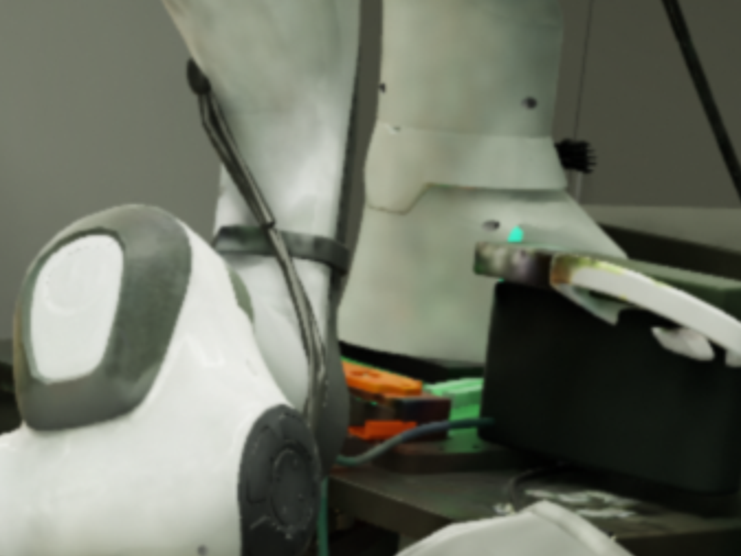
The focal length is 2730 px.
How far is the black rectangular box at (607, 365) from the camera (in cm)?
154.5
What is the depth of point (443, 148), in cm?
167.9
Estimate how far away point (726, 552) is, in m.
1.490
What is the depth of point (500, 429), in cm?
160.1
